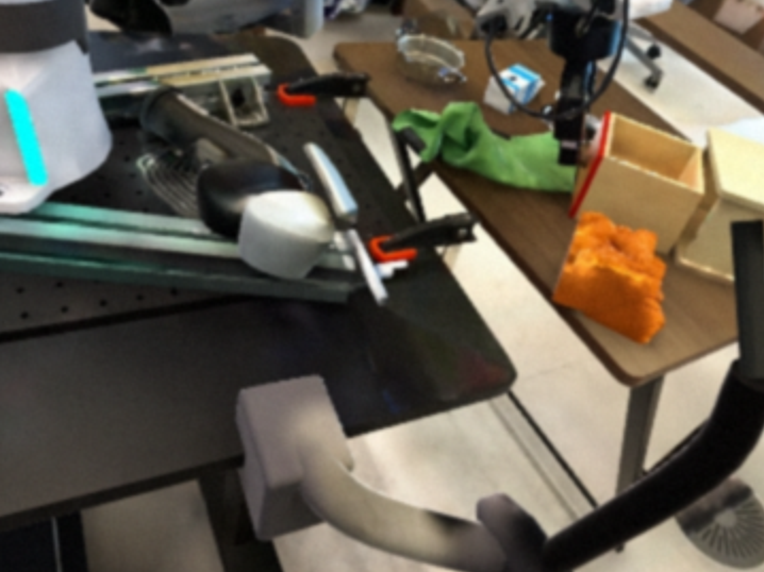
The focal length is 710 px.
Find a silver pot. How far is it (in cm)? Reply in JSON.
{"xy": [437, 62], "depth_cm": 102.4}
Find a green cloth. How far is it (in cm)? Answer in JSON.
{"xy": [424, 128], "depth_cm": 87.6}
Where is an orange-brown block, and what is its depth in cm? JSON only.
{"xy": [622, 303], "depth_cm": 67.0}
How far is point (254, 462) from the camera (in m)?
0.463
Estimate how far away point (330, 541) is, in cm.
120.0
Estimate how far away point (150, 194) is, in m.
0.628
